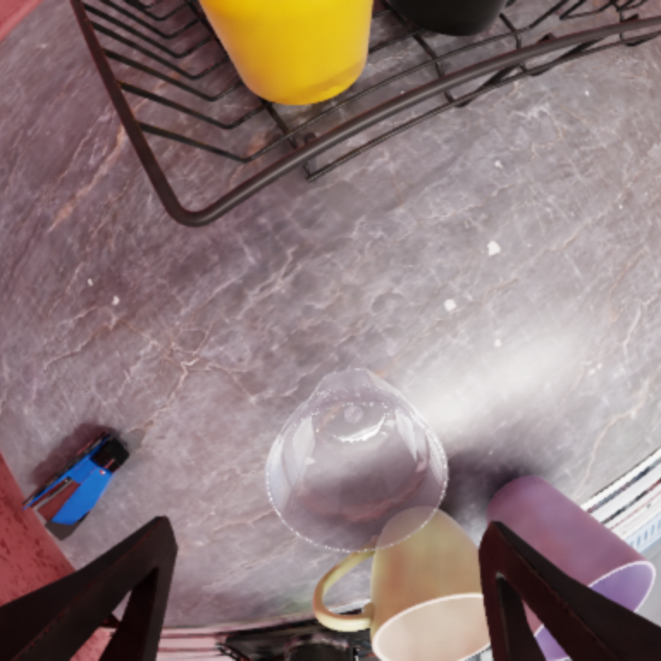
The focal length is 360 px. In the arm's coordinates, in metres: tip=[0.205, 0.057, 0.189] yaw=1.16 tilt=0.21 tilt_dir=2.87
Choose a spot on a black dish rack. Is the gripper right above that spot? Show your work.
Black dish rack: at (136, 136)
Going straight down, the gripper lands at: (337, 396)
Error right in the image ≈ -0.069 m
Error up in the image ≈ 0.123 m
Image right, in the arm's axes = (cos(yaw), sin(yaw)) = (cos(1.16), sin(1.16)) = (0.399, 0.917)
Image up, in the arm's axes = (-sin(yaw), cos(yaw)) = (-0.917, 0.399)
Move = error right × image right + error up × image up = -0.069 × (0.399, 0.917) + 0.123 × (-0.917, 0.399) = (-0.140, -0.014) m
Goal = tip + move = (0.205, 0.057) + (-0.140, -0.014) = (0.065, 0.043) m
Length of the move = √((-0.140)² + (-0.014)²) = 0.141 m
Lined up (within 0.02 m)? 0.141 ≥ 0.02, so no
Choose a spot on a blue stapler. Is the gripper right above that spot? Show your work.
Blue stapler: at (86, 467)
Going straight down, the gripper lands at: (337, 396)
Error right in the image ≈ -0.193 m
Error up in the image ≈ -0.069 m
Image right, in the arm's axes = (cos(yaw), sin(yaw)) = (cos(1.16), sin(1.16)) = (0.399, 0.917)
Image up, in the arm's axes = (-sin(yaw), cos(yaw)) = (-0.917, 0.399)
Move = error right × image right + error up × image up = -0.193 × (0.399, 0.917) + (-0.069) × (-0.917, 0.399) = (-0.014, -0.205) m
Goal = tip + move = (0.205, 0.057) + (-0.014, -0.205) = (0.191, -0.148) m
Length of the move = √((-0.014)² + (-0.205)²) = 0.205 m
Lined up (within 0.02 m)? 0.205 ≥ 0.02, so no
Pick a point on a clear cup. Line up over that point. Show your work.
Clear cup: at (348, 489)
Going straight down, the gripper lands at: (337, 396)
Error right in the image ≈ 0.009 m
Error up in the image ≈ -0.046 m
Image right, in the arm's axes = (cos(yaw), sin(yaw)) = (cos(1.16), sin(1.16)) = (0.399, 0.917)
Image up, in the arm's axes = (-sin(yaw), cos(yaw)) = (-0.917, 0.399)
Move = error right × image right + error up × image up = 0.009 × (0.399, 0.917) + (-0.046) × (-0.917, 0.399) = (0.046, -0.010) m
Goal = tip + move = (0.205, 0.057) + (0.046, -0.010) = (0.251, 0.047) m
Length of the move = √(0.046² + (-0.010)²) = 0.047 m
Lined up already (within 0.02 m)? 0.047 ≥ 0.02, so no
